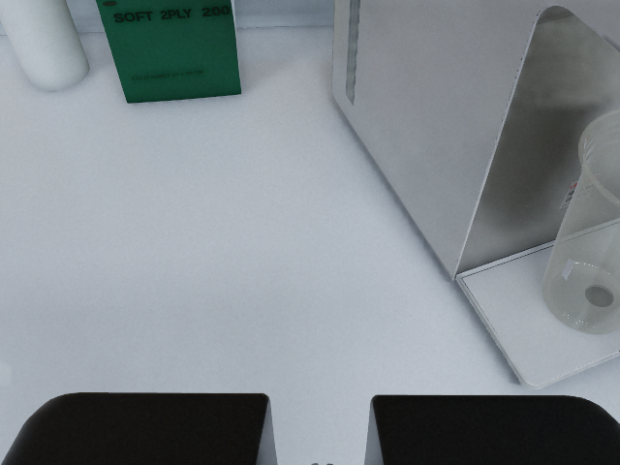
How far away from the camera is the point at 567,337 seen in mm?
426

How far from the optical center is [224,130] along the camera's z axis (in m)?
0.592

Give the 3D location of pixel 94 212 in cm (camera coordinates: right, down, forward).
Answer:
(-18.6, -1.7, 52.8)

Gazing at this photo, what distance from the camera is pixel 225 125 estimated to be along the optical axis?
596mm

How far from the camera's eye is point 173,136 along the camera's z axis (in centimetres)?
58.7

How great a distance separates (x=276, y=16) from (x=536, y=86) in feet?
1.417

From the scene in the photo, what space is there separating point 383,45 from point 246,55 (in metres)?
0.247

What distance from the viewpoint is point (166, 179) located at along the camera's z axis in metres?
0.552

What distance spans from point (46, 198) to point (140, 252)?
0.361ft

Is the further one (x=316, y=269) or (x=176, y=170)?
(x=176, y=170)

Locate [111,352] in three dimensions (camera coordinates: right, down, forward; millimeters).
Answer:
(-144, 87, 446)

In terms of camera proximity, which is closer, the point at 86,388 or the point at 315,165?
the point at 86,388

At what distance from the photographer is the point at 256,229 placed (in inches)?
20.31

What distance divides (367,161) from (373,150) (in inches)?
1.04

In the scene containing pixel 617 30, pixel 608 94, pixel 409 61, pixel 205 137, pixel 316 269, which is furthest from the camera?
pixel 205 137

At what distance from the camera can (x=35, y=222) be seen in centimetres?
52.2

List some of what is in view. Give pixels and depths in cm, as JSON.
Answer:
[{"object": "flat rectangular tray", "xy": [485, 319], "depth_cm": 43.6}]

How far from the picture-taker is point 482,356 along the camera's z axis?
443 millimetres
